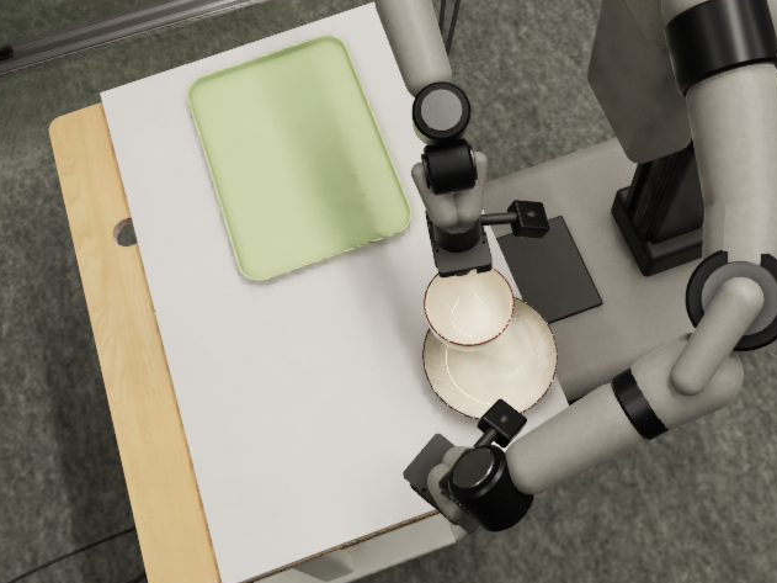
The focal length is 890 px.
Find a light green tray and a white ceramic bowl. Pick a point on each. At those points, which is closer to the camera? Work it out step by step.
Light green tray: at (310, 143), depth ≈ 137.0 cm
White ceramic bowl: at (475, 296), depth ≈ 119.1 cm
Depths: 119.1 < 137.0
Closer to the camera: white ceramic bowl
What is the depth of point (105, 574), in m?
1.757
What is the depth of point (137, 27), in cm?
222.8
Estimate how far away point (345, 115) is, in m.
1.384
